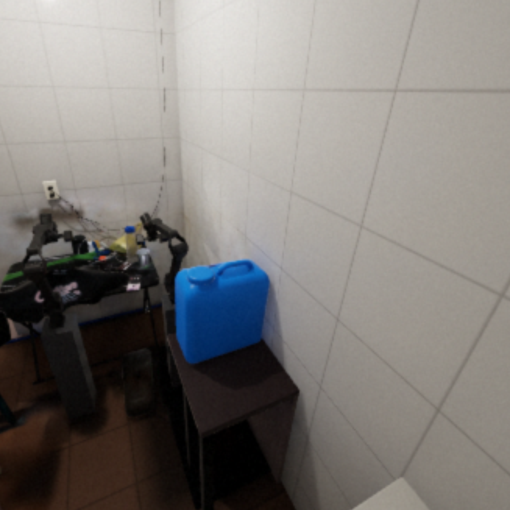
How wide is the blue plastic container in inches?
14.8
